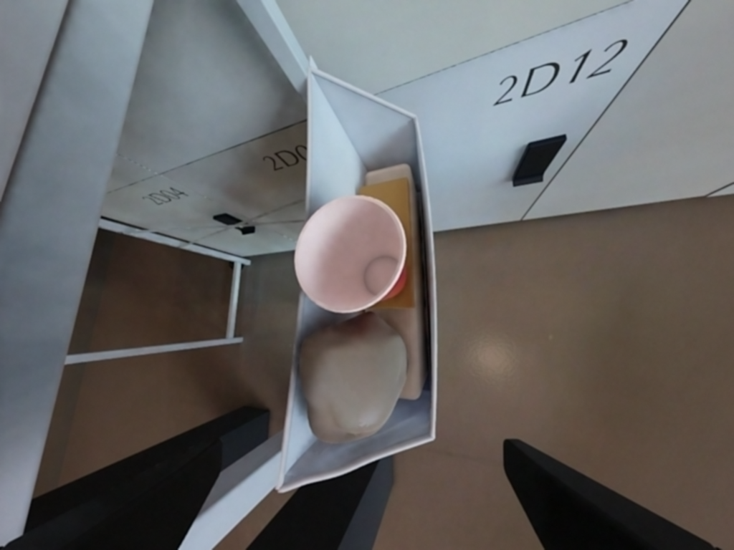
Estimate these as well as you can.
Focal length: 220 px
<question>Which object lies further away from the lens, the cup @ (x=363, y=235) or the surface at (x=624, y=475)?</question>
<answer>The surface at (x=624, y=475).</answer>
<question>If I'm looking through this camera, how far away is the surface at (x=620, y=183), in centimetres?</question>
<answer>47.7 centimetres.</answer>
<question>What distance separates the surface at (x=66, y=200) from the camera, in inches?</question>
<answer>2.9 inches.</answer>
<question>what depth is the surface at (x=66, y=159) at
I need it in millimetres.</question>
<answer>74 millimetres.</answer>
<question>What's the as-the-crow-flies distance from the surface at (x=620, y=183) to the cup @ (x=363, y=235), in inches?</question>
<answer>25.1 inches.</answer>
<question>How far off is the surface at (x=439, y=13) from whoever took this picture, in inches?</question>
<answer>8.1 inches.</answer>
